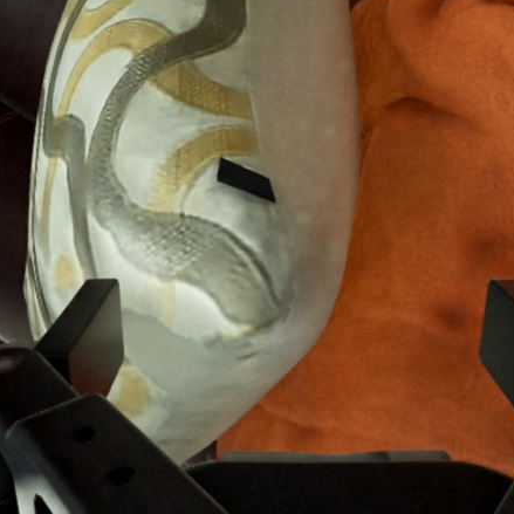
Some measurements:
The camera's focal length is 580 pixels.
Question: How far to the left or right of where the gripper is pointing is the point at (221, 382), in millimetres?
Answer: Left 28 mm.

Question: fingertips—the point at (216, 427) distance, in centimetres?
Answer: Approximately 26.7 cm.

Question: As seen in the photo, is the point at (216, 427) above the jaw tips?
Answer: No.

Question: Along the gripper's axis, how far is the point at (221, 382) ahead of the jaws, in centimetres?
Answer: Approximately 10.4 cm.

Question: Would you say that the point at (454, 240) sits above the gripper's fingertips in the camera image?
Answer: Yes.

